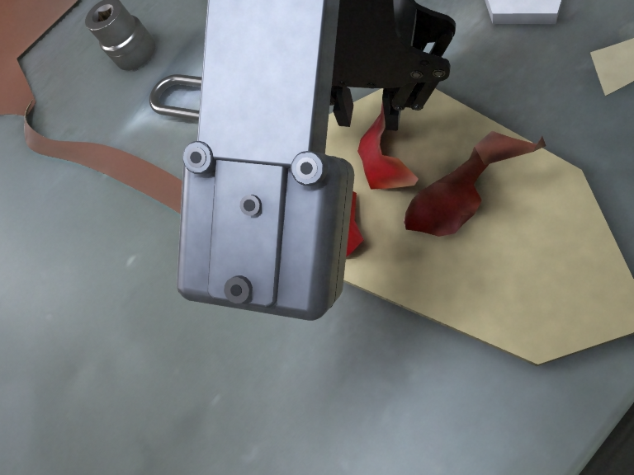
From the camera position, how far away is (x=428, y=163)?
311mm

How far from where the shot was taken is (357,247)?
11.90 inches

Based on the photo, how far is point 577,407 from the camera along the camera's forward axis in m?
0.241

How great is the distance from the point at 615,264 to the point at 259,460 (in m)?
0.213

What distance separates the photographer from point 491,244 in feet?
0.914

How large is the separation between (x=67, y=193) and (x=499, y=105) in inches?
13.02

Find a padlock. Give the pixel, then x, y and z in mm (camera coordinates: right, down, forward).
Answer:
(177, 112), at (-107, -96, 387)

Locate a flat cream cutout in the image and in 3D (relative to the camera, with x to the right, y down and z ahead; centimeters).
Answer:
(615,59), at (18.2, -10.9, 30.8)

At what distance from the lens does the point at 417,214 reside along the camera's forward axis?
0.965 feet

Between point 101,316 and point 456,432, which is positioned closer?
point 456,432

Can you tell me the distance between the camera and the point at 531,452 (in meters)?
0.239

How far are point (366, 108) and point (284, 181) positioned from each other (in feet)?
0.771

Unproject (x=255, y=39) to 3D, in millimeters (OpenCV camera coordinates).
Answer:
(-15, -47, 120)

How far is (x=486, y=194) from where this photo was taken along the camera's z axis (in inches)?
11.47

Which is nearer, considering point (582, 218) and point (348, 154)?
point (582, 218)

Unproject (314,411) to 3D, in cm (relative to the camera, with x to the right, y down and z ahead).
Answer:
(-0.2, 9.6, 27.7)

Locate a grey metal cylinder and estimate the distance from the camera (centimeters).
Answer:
(125, 49), 42.2 centimeters

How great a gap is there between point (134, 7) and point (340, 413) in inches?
16.59

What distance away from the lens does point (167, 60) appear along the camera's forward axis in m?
0.434

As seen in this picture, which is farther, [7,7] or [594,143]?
[7,7]

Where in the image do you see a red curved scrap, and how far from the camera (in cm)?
(385, 178), 30.2 cm
